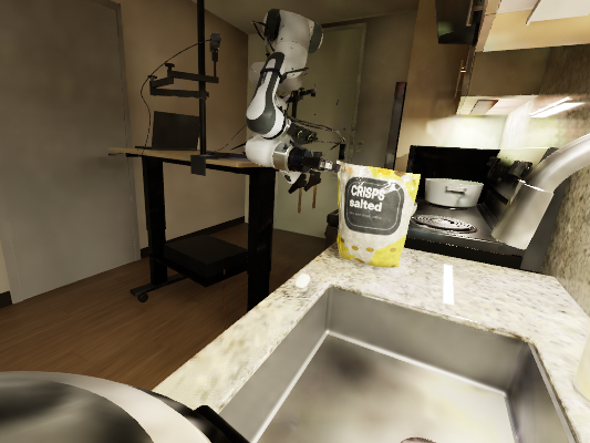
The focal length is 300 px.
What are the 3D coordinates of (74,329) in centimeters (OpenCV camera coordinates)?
(-134.7, 65.7, 174.1)

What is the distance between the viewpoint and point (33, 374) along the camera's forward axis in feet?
0.344

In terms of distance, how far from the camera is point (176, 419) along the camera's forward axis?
0.094m

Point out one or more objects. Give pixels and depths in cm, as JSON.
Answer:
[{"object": "bag", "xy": [363, 220], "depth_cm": 79.8}, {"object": "white pot", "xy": [464, 198], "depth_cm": 137.2}]

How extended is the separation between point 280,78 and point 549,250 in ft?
3.157

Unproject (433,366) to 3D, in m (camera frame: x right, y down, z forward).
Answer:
(0.298, 0.313, 0.656)

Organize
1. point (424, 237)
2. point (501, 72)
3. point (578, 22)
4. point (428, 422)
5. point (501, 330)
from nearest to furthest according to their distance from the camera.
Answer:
point (428, 422) → point (501, 330) → point (578, 22) → point (424, 237) → point (501, 72)

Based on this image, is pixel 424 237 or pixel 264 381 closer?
pixel 264 381

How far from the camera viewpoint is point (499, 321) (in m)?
0.607

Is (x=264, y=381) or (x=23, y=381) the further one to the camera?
(x=264, y=381)

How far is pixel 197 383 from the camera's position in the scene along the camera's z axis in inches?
15.50

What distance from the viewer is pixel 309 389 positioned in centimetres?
57.4

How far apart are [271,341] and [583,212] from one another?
0.827 m

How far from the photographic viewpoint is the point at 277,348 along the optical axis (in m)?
0.503

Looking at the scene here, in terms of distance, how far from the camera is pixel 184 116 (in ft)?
6.046

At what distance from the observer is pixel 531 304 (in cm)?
69.0

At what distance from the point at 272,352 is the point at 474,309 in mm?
446

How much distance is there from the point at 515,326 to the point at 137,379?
1.572 meters
